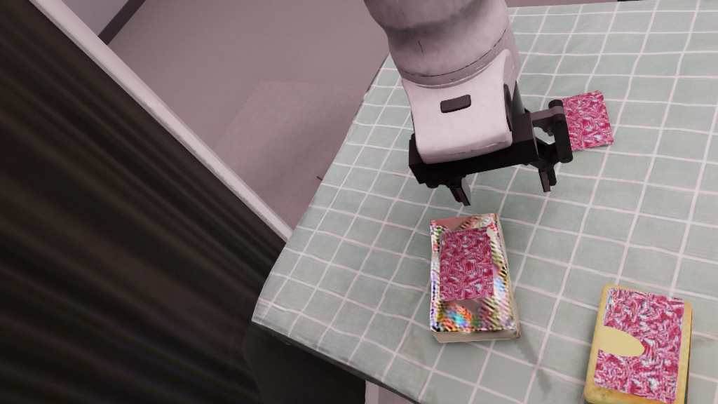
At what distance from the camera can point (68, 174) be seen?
1.698ft

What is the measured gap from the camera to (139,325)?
1.831 ft

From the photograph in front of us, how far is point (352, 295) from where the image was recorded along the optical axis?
24.90 inches

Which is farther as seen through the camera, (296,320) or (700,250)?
(296,320)

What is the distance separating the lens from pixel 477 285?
1.776 ft

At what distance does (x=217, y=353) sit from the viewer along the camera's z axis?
0.661 meters

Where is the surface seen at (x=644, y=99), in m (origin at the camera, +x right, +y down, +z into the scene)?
(0.337, -0.120, 0.616)

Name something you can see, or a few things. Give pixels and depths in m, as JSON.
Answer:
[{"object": "pink mottled card", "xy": [463, 247], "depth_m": 0.574}, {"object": "yellow sponge", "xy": [610, 339], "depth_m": 0.432}]

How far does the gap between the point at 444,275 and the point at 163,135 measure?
386 mm

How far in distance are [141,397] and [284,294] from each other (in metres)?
0.200

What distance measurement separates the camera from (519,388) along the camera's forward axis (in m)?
0.496

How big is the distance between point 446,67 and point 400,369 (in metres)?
0.335

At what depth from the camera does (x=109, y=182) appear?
56.2cm

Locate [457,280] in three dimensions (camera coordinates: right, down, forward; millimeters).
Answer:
(104, 84, 553)

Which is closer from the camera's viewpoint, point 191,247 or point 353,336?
point 353,336

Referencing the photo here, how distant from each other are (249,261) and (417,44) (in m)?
0.502

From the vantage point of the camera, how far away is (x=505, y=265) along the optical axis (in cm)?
54.5

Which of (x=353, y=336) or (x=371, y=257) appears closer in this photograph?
(x=353, y=336)
